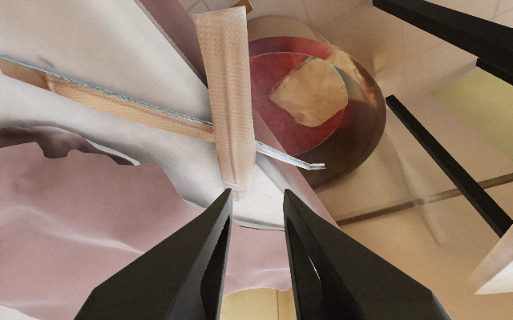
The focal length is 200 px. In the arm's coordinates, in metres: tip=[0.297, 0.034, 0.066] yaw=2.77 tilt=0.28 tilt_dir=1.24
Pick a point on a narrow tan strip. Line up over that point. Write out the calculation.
Narrow tan strip: at (191, 125)
Where the gripper would land: (257, 164)
Error right in the picture ≈ -0.036 m
Error up in the picture ≈ 0.037 m
Picture right, in the arm's axes = (cos(yaw), sin(yaw)) = (cos(2.77), sin(2.77)) = (-0.932, 0.363)
Picture up, in the arm's axes = (-sin(yaw), cos(yaw)) = (-0.363, -0.932)
Move = error right × picture right + error up × picture up = -0.036 × (-0.932, 0.363) + 0.037 × (-0.363, -0.932) = (0.020, -0.048) m
Goal = tip + move = (0.297, 0.034) + (0.020, -0.048) = (0.317, -0.014) m
Distance to move = √(0.020² + (-0.048)²) = 0.052 m
Lined up to begin with (within 0.02 m)? 0.052 ≥ 0.02, so no
